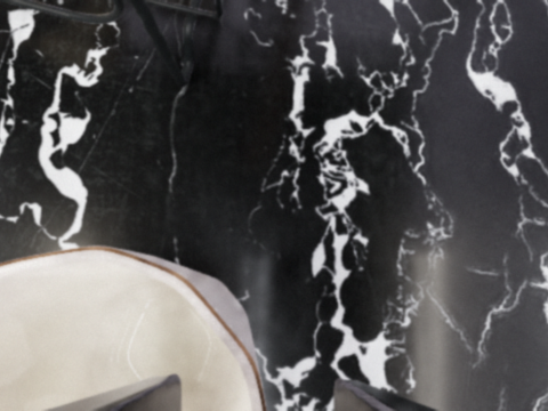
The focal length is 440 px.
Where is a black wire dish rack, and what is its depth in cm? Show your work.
Location: (192, 15)
Edges: (175, 3), (175, 81)
Size in pixels = 81 - 3 = 78 px
True size ~ 3.4 cm
Distance = focal length * true size / size in pixels = 440 * 3.4 / 78 = 19.2 cm
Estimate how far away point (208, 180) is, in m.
0.22
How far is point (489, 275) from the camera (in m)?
0.21
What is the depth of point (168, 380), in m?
0.09
